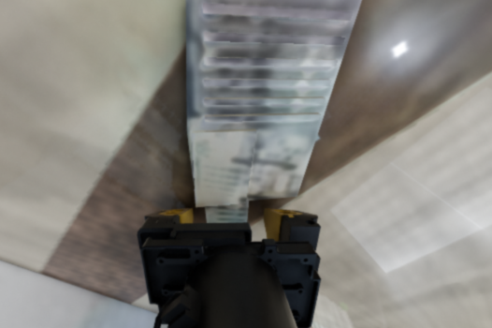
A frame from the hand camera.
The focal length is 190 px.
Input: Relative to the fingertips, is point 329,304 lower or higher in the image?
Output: Point 329,304 is lower in the image.
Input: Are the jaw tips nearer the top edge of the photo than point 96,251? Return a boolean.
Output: True.
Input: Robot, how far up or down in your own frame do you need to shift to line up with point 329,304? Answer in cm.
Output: Nudge it 23.3 centimetres down.
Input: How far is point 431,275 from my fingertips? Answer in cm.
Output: About 34.0 centimetres.
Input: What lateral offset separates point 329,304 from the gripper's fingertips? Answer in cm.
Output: 19.9 centimetres to the right to line up with point 329,304.
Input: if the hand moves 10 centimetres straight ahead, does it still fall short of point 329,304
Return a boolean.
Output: false
